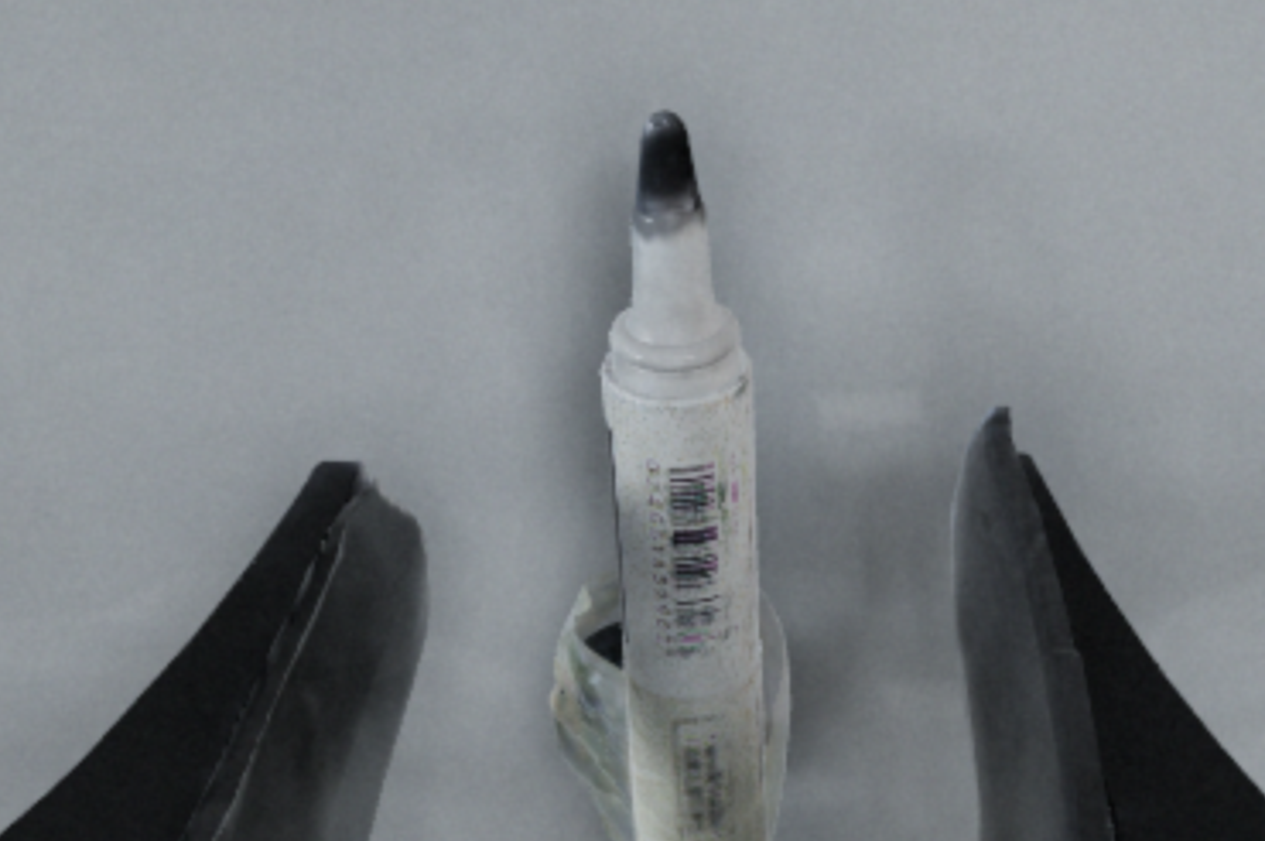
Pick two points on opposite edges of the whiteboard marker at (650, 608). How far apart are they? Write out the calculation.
Physical span ~ 2.4 cm
Edge pixels: (571, 610), (772, 607)
Span in the image = sqrt((772 - 571)**2 + (610 - 607)**2) = 201 px
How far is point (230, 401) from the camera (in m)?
0.159
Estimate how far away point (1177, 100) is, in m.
0.139
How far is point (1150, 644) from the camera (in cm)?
17.9
